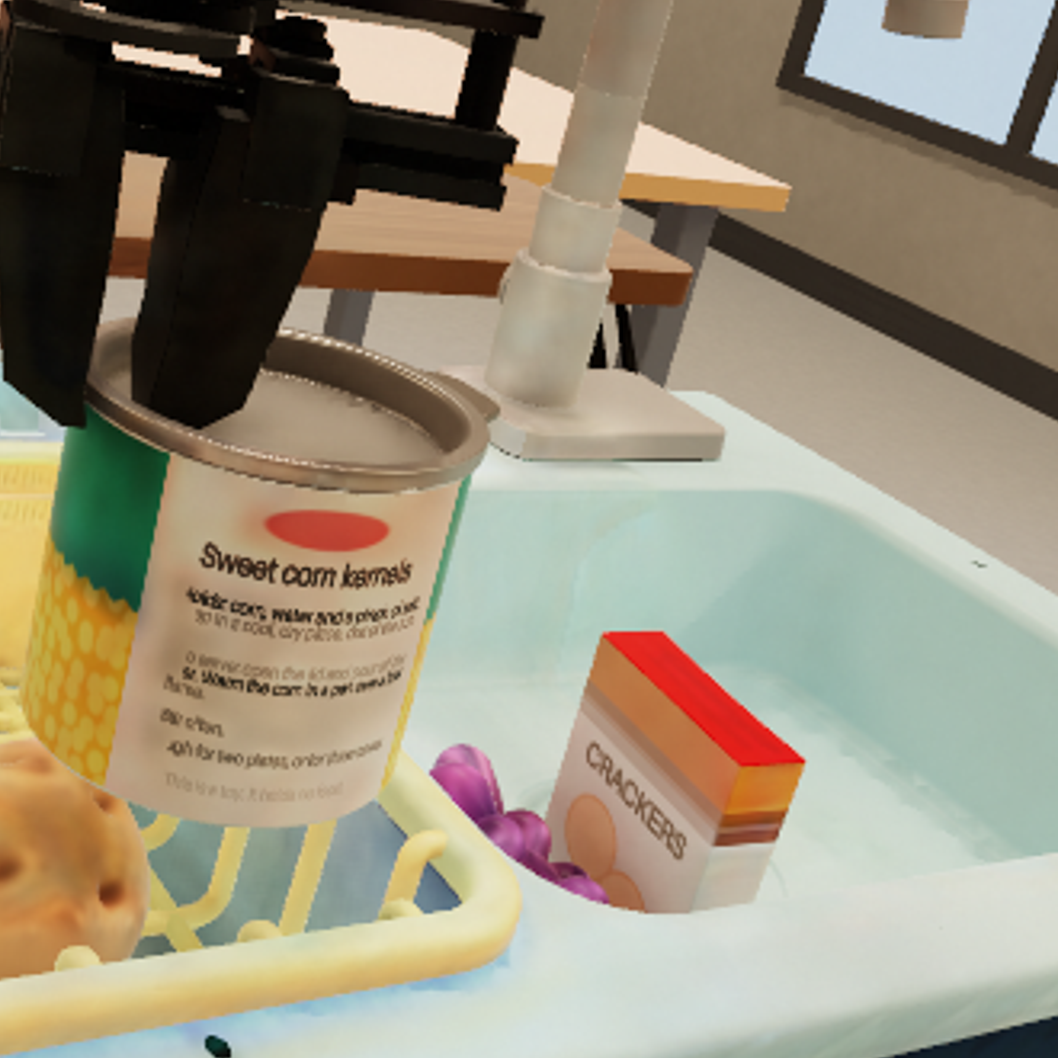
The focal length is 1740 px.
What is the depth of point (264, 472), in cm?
22.7
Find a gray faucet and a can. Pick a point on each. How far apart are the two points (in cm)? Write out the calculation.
Gray faucet: at (530, 331), depth ≈ 49.0 cm
Can: at (264, 719), depth ≈ 24.1 cm
Offset in the image plane ≈ 10.1 cm
Depth offset = 49.0 - 24.1 = 24.9 cm
Distance = sqrt(offset in the image plane^2 + depth offset^2) = sqrt(10.1^2 + 24.9^2) = 26.9 cm
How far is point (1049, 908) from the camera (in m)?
0.316
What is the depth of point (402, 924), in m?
0.260
